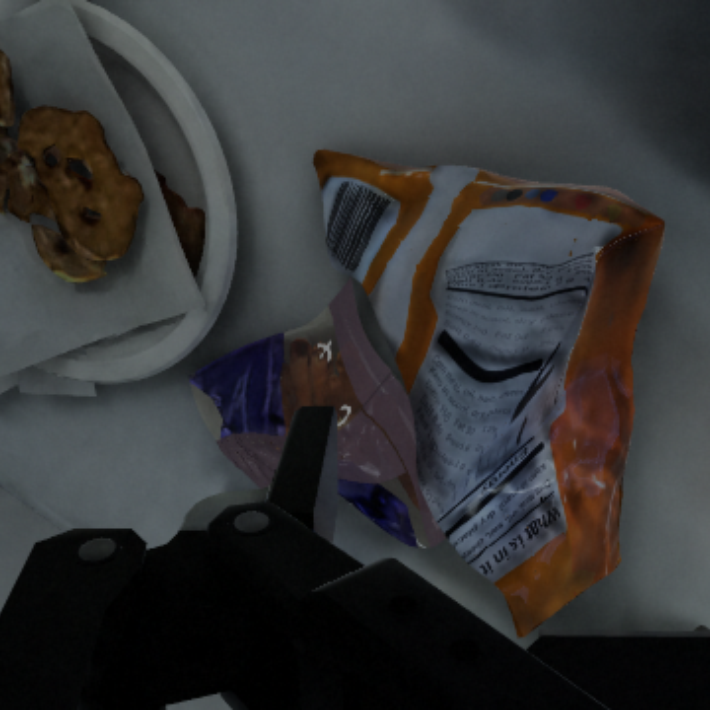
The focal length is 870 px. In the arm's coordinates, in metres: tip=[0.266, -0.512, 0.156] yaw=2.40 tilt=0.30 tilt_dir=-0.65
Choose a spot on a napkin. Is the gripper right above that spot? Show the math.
Napkin: pixel (0, 300)
Where the gripper would land: (597, 292)
Gap right in the picture ≈ -0.236 m
Gap up in the picture ≈ -0.036 m
Picture right, in the arm's axes = (cos(yaw), sin(yaw)) = (cos(2.40), sin(2.40)) = (-0.737, 0.675)
Picture up, in the arm's axes = (-sin(yaw), cos(yaw)) = (-0.675, -0.737)
Move = gap right × picture right + gap up × picture up = -0.236 × (-0.737, 0.675) + (-0.036) × (-0.675, -0.737) = (0.198, -0.133) m
Goal = tip + move = (0.266, -0.512) + (0.198, -0.133) = (0.464, -0.645) m
Length of the move = √(0.198² + (-0.133)²) = 0.239 m
Lined up (within 0.02 m)? 0.239 ≥ 0.02, so no
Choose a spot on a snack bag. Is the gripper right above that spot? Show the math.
Snack bag: pixel (501, 395)
Where the gripper would land: (597, 292)
Gap right in the picture ≈ -0.024 m
Gap up in the picture ≈ -0.030 m
Picture right, in the arm's axes = (cos(yaw), sin(yaw)) = (cos(2.40), sin(2.40)) = (-0.737, 0.675)
Picture up, in the arm's axes = (-sin(yaw), cos(yaw)) = (-0.675, -0.737)
Move = gap right × picture right + gap up × picture up = -0.024 × (-0.737, 0.675) + (-0.030) × (-0.675, -0.737) = (0.038, 0.006) m
Goal = tip + move = (0.266, -0.512) + (0.038, 0.006) = (0.304, -0.506) m
Length of the move = √(0.038² + 0.006²) = 0.038 m
Lined up (within 0.02 m)? 0.038 ≥ 0.02, so no
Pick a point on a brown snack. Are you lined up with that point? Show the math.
Brown snack: pixel (68, 210)
Where the gripper would land: (597, 292)
Gap right in the picture ≈ -0.204 m
Gap up in the picture ≈ 0.001 m
Picture right, in the arm's axes = (cos(yaw), sin(yaw)) = (cos(2.40), sin(2.40)) = (-0.737, 0.675)
Picture up, in the arm's axes = (-sin(yaw), cos(yaw)) = (-0.675, -0.737)
Move = gap right × picture right + gap up × picture up = -0.204 × (-0.737, 0.675) + 0.001 × (-0.675, -0.737) = (0.150, -0.138) m
Goal = tip + move = (0.266, -0.512) + (0.150, -0.138) = (0.416, -0.650) m
Length of the move = √(0.150² + (-0.138)²) = 0.204 m
Lined up (within 0.02 m)? 0.204 ≥ 0.02, so no
